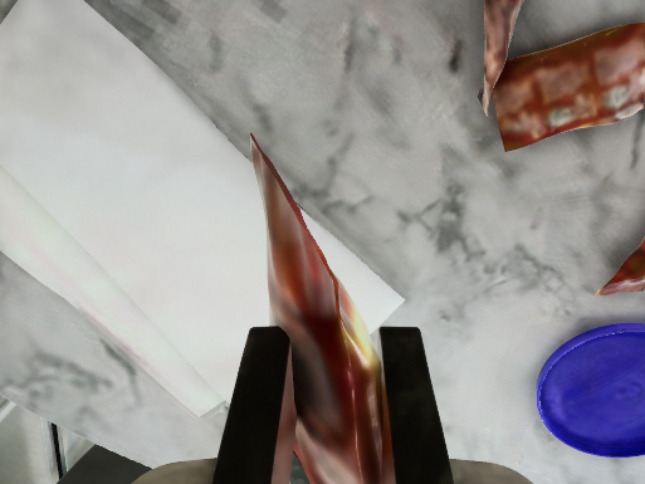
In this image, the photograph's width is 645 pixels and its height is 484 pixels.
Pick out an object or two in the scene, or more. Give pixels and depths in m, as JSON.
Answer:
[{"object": "sweet", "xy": [299, 287], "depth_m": 0.086}, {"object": "reddish-brown wrapper", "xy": [557, 96], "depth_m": 0.232}, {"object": "blue lid", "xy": [611, 375], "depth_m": 0.298}, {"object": "white folded sheet", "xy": [68, 132], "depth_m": 0.283}, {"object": "twisted reddish-brown packet", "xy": [635, 277], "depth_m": 0.253}, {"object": "paper towel", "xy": [29, 221], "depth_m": 0.315}]

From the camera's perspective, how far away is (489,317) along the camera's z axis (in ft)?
0.979

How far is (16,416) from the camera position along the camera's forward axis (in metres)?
0.928

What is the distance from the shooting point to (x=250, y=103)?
265 millimetres

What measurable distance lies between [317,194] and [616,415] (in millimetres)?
202

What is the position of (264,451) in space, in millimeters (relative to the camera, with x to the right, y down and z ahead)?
(-7, 26, 73)

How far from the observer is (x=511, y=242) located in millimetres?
276

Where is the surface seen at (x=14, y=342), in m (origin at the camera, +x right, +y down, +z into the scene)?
(-0.190, 0.062, 0.363)

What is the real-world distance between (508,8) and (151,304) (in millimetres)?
234

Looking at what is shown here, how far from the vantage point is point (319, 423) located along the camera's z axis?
0.092m

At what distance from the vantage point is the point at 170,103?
0.883 ft

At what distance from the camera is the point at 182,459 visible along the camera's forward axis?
0.390m

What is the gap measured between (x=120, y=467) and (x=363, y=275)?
652mm

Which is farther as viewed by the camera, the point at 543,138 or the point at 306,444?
the point at 543,138

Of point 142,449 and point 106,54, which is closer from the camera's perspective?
point 106,54

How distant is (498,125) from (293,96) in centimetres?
9.1

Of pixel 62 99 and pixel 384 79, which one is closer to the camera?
pixel 384 79

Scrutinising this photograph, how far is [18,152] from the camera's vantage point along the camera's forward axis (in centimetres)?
29.2
